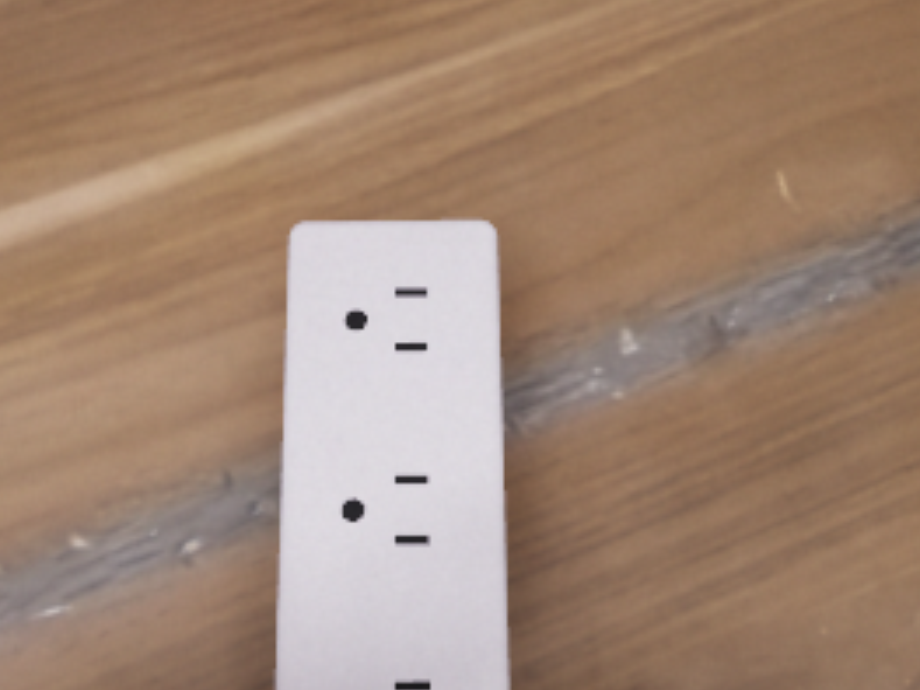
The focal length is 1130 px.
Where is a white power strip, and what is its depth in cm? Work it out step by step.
Location: (435, 614)
Endpoints: (279, 597), (507, 597)
Span in pixels = 507 - 279 = 228 px
Actual span ≈ 4.6 cm
Depth = focal length * actual span / span in pixels = 1130 * 4.6 / 228 = 22.8 cm
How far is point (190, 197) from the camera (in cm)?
30.4
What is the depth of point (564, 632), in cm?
27.1
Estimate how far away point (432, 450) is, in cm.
23.5
